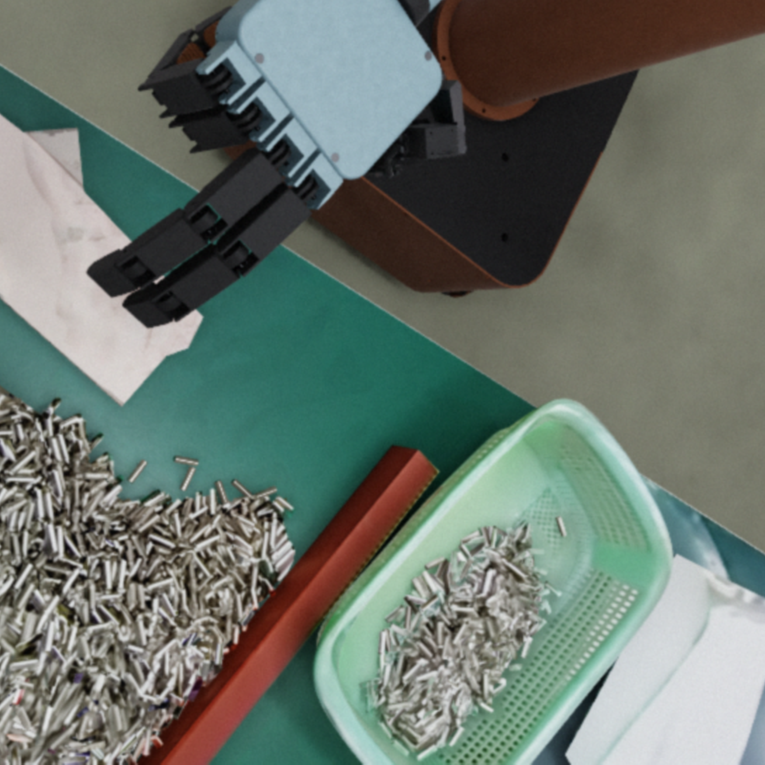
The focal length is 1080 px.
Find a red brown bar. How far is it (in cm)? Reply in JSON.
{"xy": [400, 481], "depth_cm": 80.2}
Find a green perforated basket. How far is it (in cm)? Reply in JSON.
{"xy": [566, 467], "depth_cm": 89.5}
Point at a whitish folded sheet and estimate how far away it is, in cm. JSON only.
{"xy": [2, 207], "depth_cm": 67.9}
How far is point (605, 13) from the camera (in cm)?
116.7
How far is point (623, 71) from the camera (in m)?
1.248
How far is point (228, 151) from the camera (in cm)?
148.2
